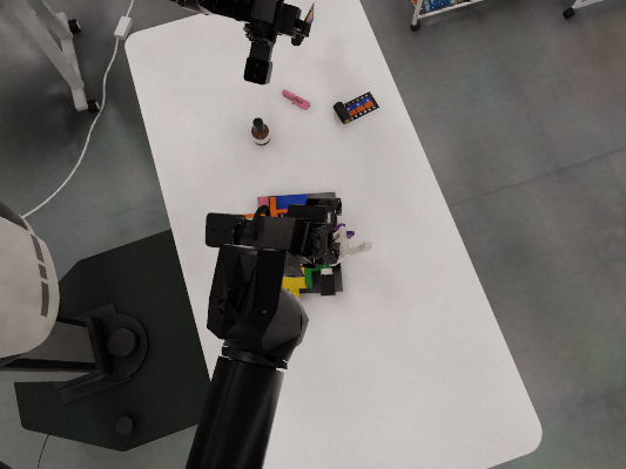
In camera coordinates, the film located at (343,114) has a depth of 114.7 centimetres.
The image puts the surface at (202,19) at a depth of 125.5 centimetres.
The 3D distance between the film located at (343,114) and the surface at (15,267) comes to 74.4 centimetres.
